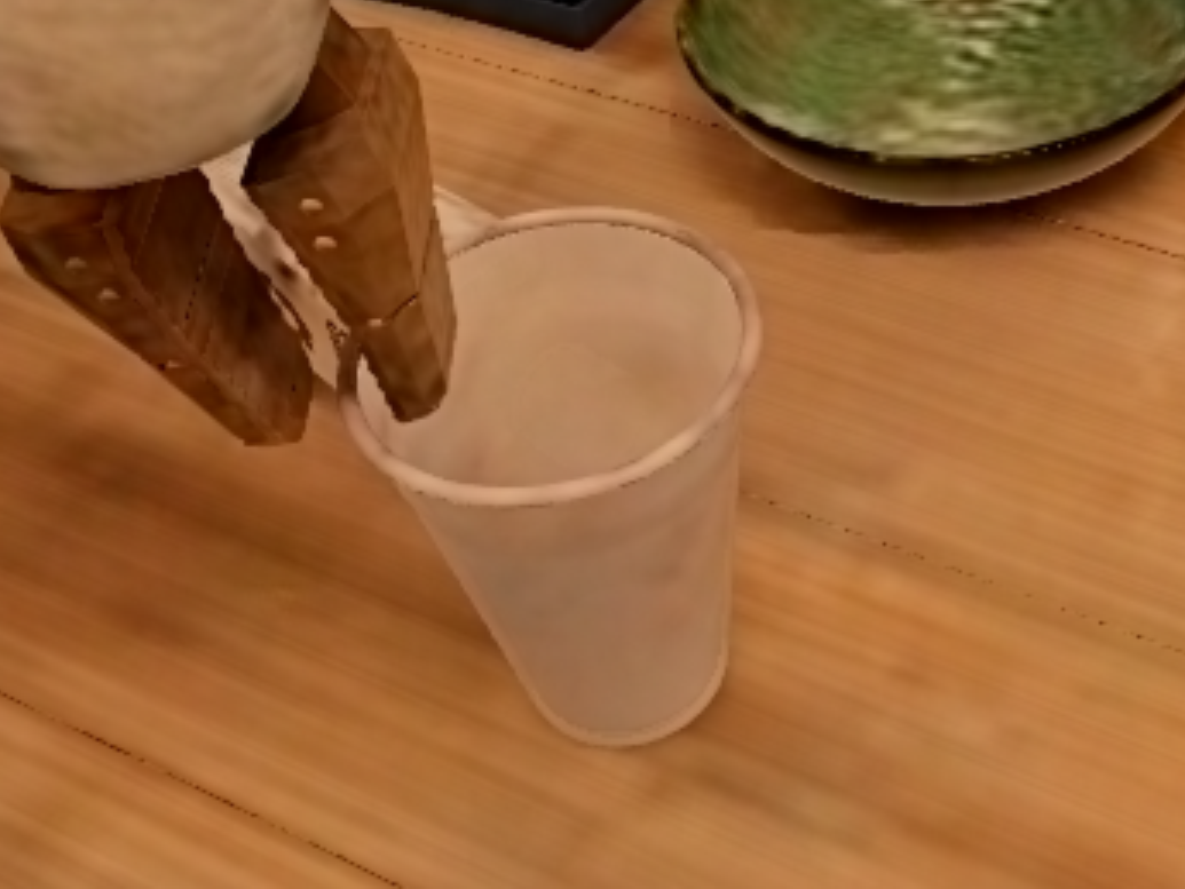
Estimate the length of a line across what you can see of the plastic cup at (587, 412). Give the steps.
Physical span ≈ 12.4 cm
Endpoints: (463, 233), (731, 620)
Span in pixels = √((731 - 463)² + (620 - 233)²) = 471 px
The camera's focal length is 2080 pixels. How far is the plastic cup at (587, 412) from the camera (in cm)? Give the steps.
Distance = focal length · physical span / span in pixels = 2080 · 12.4 / 471 = 54.8 cm
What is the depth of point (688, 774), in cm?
56.0
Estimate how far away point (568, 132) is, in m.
0.78
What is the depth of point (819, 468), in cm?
64.0
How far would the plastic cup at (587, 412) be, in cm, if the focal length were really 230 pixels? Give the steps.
Distance = focal length · physical span / span in pixels = 230 · 12.4 / 471 = 6.1 cm
